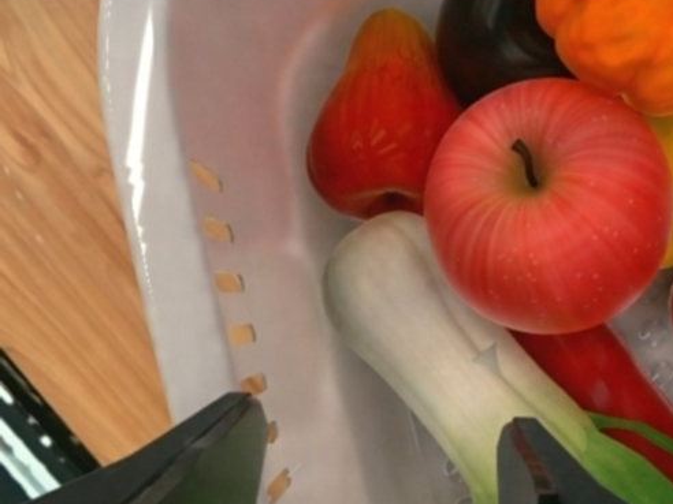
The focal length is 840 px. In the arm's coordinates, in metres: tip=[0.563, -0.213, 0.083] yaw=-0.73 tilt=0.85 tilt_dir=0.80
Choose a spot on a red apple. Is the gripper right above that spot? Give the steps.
Red apple: pixel (554, 183)
Where the gripper would land: (384, 345)
Offset right in the image ≈ 0.046 m
Offset up in the image ≈ 0.051 m
Image right, in the arm's axes = (cos(yaw), sin(yaw)) = (cos(-0.73), sin(-0.73)) = (0.745, -0.667)
Image up, in the arm's axes = (-sin(yaw), cos(yaw)) = (0.667, 0.745)
Move = offset right × image right + offset up × image up = 0.046 × (0.745, -0.667) + 0.051 × (0.667, 0.745) = (0.068, 0.007) m
Goal = tip + move = (0.563, -0.213) + (0.068, 0.007) = (0.631, -0.206) m
Length of the move = √(0.068² + 0.007²) = 0.068 m
Lined up (within 0.02 m)? 0.068 ≥ 0.02, so no
